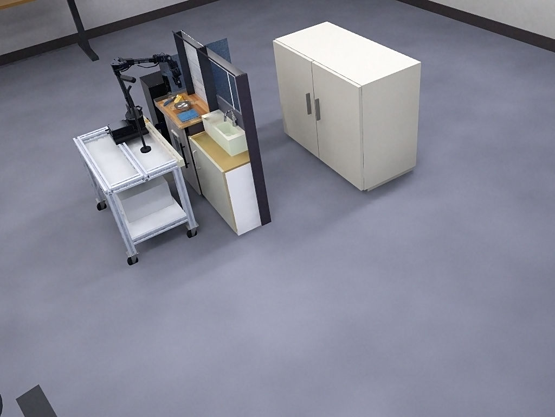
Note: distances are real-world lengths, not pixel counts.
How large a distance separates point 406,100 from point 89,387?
6.937 ft

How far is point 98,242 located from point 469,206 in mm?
2090

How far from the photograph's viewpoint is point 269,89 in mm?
4344

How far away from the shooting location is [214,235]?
118.61 inches

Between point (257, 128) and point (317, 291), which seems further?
point (257, 128)

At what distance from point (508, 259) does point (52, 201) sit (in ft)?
8.922

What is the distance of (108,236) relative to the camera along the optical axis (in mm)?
3117

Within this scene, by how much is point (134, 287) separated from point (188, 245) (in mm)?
378

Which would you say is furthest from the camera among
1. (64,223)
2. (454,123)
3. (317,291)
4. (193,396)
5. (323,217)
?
(454,123)

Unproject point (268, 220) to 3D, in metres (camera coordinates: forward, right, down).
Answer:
(3.026, -0.053, 0.065)

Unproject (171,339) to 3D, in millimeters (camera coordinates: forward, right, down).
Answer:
(2476, -487, 599)

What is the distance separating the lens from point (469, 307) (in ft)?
7.932

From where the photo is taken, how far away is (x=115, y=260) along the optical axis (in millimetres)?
2948

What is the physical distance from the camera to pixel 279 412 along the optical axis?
2.126m

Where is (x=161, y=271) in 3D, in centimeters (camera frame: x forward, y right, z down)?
(283.3, -60.9, 33.2)

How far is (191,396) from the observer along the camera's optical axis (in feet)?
7.310

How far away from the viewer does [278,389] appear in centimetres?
220.6

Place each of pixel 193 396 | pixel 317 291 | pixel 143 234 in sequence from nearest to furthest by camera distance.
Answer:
pixel 193 396 → pixel 317 291 → pixel 143 234

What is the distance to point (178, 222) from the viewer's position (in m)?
2.919

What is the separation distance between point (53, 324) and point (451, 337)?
6.128 ft

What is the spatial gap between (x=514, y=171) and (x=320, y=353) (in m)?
1.678

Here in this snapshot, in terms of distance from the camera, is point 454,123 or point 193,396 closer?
point 193,396

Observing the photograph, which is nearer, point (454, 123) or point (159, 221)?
point (159, 221)
